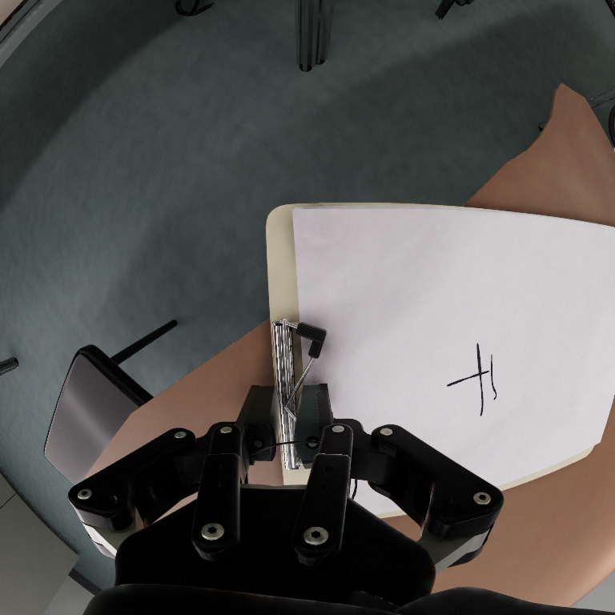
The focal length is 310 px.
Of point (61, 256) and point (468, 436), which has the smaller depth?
Point (468, 436).

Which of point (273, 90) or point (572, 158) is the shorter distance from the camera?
Point (572, 158).

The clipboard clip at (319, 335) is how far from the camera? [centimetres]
About 15.4 centimeters.

